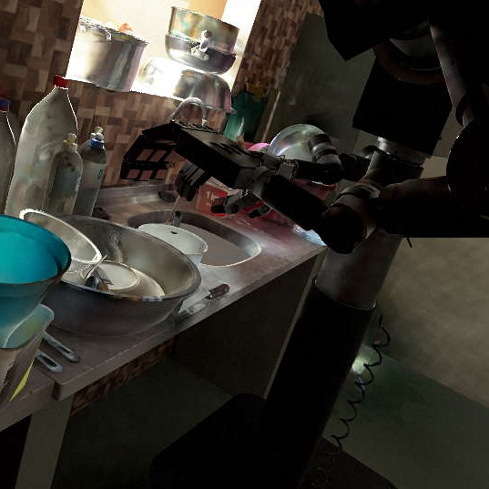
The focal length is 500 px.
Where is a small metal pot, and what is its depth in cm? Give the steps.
Location: (182, 28)
Edges: (169, 19), (236, 39)
Size in the image = √((236 − 169)² + (39 − 19)²) = 70 px
Physical size ≈ 22.5 cm
Depth = focal length × physical size ÷ size in the image = 500 × 22.5 ÷ 70 = 160.7 cm
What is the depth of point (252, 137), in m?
2.114
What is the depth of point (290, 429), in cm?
121.8
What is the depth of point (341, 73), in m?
2.072
